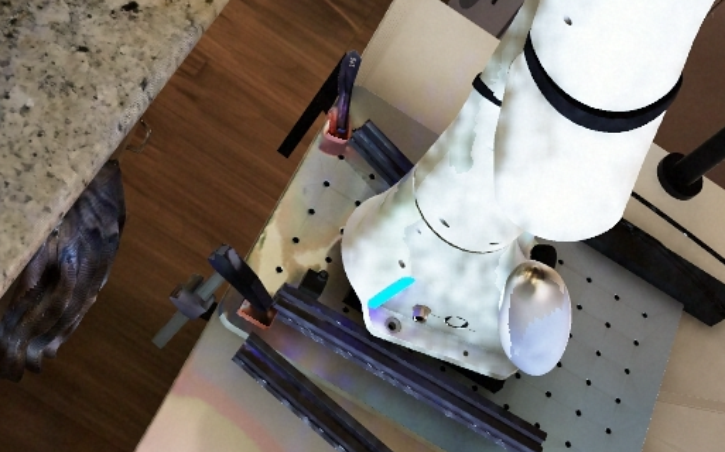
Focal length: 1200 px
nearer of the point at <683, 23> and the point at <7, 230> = The point at <683, 23>.
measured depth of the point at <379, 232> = 110.9 centimetres.
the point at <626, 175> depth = 83.0 centimetres.
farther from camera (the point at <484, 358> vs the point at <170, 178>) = The point at <170, 178>.
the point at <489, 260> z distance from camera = 106.7 centimetres.
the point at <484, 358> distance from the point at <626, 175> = 37.4 centimetres.
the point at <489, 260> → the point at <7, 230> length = 43.6 centimetres.
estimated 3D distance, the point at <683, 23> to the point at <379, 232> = 42.0 centimetres.
